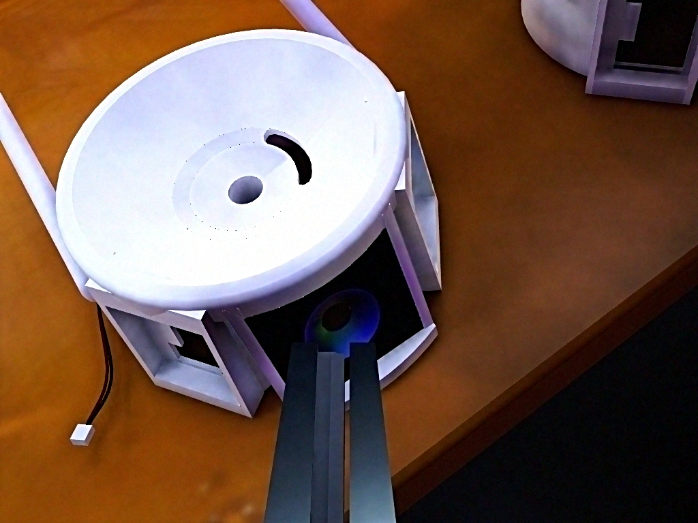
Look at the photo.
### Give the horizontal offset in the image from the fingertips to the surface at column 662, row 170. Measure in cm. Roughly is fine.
right by 10

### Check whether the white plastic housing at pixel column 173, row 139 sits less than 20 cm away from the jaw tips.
Yes

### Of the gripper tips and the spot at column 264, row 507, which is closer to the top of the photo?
The gripper tips

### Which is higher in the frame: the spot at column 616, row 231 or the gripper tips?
The spot at column 616, row 231

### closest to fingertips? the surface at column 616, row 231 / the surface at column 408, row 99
surface at column 616, row 231

